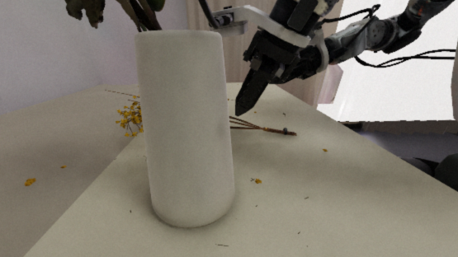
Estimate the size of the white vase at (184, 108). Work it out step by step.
Actual size ≈ 13.5 cm
Edges: (177, 29), (195, 227)
Size in the image = sqrt((195 - 177)^2 + (227 - 29)^2) = 199 px
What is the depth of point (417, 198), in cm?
16.7
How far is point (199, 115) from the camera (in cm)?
10.5
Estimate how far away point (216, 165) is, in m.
0.125
